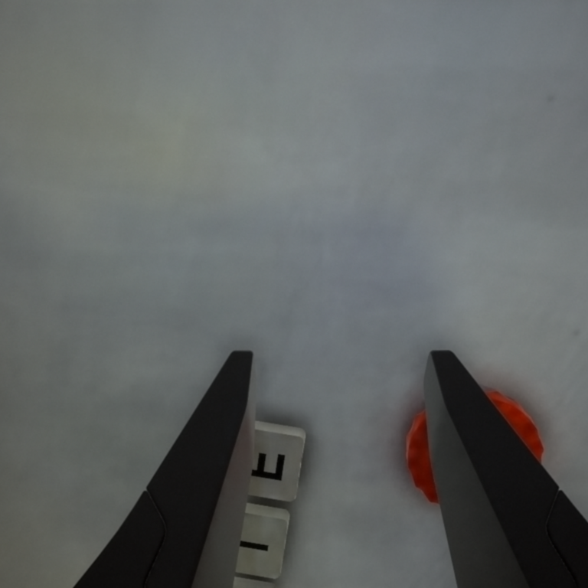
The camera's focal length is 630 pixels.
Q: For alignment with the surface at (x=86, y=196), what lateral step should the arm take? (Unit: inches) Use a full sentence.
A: The side offset from the fingertips to the surface at (x=86, y=196) works out to 2.3 inches left.
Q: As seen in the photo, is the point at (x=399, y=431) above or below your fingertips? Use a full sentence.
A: In the photo, the point at (x=399, y=431) is below the fingertips.
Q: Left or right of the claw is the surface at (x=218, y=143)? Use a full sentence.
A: From the hand's current position, the surface at (x=218, y=143) is to the left.
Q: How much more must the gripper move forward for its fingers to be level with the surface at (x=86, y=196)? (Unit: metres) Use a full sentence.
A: Looking down the gripper's axis, the fingertips are behind the surface at (x=86, y=196) by 0.043 metres.
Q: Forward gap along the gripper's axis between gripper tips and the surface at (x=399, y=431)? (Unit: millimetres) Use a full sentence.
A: For the fingertips to be even with the surface at (x=399, y=431), the arm must advance 12 millimetres.
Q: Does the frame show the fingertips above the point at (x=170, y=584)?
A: Yes.
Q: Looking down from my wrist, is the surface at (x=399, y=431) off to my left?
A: no
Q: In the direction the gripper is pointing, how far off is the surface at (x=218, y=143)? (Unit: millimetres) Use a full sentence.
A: Along where the gripper points, the separation between its tips and the surface at (x=218, y=143) is 46 millimetres.
